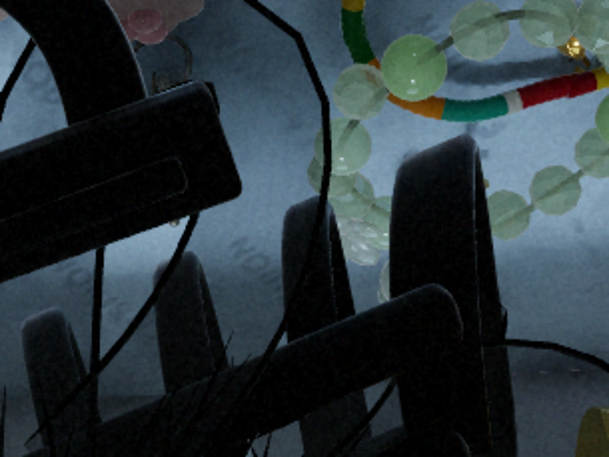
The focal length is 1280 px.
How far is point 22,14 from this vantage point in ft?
0.281

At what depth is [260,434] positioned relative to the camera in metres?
0.089

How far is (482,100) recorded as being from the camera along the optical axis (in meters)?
0.175

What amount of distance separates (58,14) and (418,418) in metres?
0.038

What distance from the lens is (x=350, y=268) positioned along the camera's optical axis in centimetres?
19.9

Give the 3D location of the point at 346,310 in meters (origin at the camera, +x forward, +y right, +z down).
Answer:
(0.114, 0.004, 0.007)

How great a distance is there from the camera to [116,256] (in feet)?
0.631

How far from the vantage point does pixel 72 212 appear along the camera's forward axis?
0.080 metres

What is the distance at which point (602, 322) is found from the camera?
212 mm

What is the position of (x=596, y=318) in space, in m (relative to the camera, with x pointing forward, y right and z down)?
(0.211, 0.047, 0.015)

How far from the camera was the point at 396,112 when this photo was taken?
0.599 ft

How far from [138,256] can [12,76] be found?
10.5 cm
